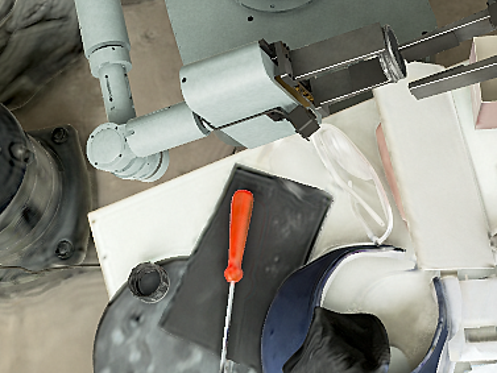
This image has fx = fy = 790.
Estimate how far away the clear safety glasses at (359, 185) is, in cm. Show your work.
True size ≈ 16.0 cm
Edges: (324, 124), (388, 235)
Size in pixels = sqrt((388 - 324)^2 + (235 - 124)^2) = 128 px
Distance from the camera = focal length * true size / size in pixels = 790 * 16.0 / 128 = 98.8 cm
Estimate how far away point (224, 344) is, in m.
0.900
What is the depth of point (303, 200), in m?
0.979
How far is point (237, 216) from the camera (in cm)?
95.1
